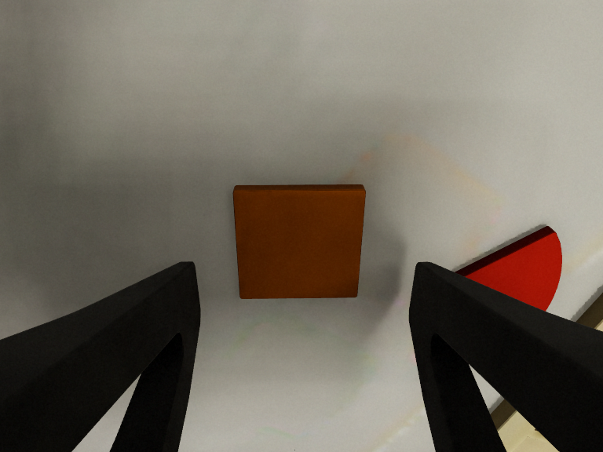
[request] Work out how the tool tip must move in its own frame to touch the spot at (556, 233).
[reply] Right 51 mm, then up 10 mm, then forward 5 mm.
